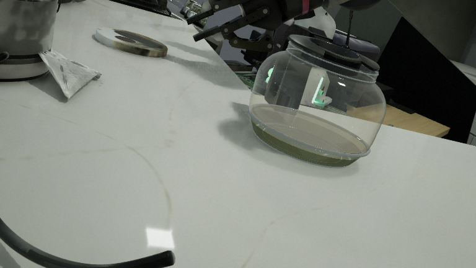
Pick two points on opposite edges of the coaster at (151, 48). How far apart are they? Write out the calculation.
True size ≈ 9.7 cm
Edges: (95, 32), (167, 52)
Size in pixels = √((167 - 95)² + (52 - 32)²) = 75 px
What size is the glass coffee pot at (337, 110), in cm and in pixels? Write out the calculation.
True size ≈ 12.2 cm
Edges: (257, 73), (381, 125)
Size in pixels = √((381 - 257)² + (125 - 73)²) = 134 px
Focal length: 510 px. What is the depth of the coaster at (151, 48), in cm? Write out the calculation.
Depth = focal length × true size / size in pixels = 510 × 9.7 / 75 = 66.0 cm
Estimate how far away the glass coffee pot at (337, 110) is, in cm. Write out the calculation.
Depth = focal length × true size / size in pixels = 510 × 12.2 / 134 = 46.4 cm
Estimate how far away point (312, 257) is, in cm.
30.5
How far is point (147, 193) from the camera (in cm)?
31.7
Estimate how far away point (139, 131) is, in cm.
41.0
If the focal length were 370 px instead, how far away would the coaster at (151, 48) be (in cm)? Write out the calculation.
Depth = focal length × true size / size in pixels = 370 × 9.7 / 75 = 47.9 cm
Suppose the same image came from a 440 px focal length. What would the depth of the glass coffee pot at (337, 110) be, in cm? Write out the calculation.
Depth = focal length × true size / size in pixels = 440 × 12.2 / 134 = 40.1 cm
